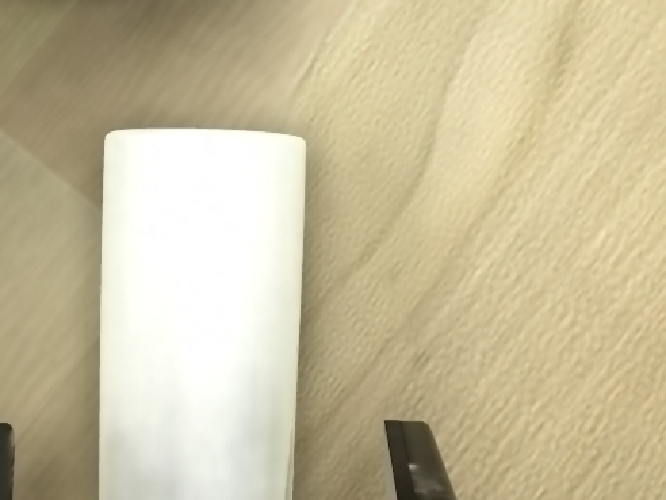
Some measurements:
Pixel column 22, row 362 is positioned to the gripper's left.
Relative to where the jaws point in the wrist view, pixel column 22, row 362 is 1.1 cm up.
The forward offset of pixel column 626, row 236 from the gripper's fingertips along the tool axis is 2.9 cm.
